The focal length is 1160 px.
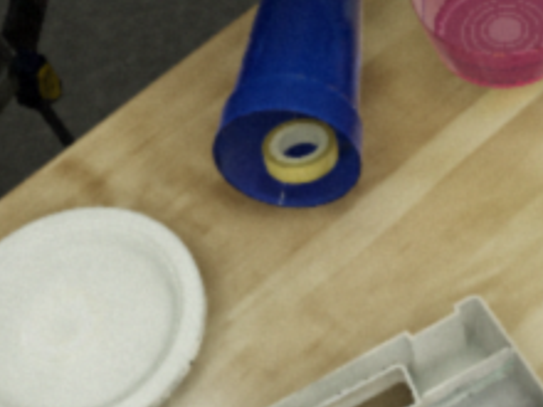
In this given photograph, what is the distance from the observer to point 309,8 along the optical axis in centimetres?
71.5

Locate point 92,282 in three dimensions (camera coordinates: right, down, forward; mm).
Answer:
(-106, 48, 706)

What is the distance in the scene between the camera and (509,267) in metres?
0.667

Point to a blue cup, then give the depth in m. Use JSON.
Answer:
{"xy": [307, 60], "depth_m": 0.684}

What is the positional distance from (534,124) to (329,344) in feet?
0.642

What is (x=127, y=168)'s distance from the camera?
30.15 inches

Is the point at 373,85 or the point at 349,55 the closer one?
the point at 349,55

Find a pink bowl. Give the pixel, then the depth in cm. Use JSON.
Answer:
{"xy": [517, 1], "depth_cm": 77.8}

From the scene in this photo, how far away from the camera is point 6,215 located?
0.763 m

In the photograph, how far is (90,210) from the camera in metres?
0.719

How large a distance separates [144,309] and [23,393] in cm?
8.2

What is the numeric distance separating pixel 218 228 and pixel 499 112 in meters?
0.193

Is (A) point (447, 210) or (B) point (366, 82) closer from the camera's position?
(A) point (447, 210)

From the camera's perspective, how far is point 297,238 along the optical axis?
2.326ft

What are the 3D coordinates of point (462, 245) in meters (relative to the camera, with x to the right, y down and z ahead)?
(0.114, 0.025, 0.682)

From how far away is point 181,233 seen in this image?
0.728m

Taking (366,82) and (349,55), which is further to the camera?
(366,82)

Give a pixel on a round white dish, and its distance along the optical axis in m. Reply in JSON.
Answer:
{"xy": [132, 331], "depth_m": 0.681}

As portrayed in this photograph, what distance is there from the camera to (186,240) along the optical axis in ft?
2.377

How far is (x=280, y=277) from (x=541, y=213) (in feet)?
0.532
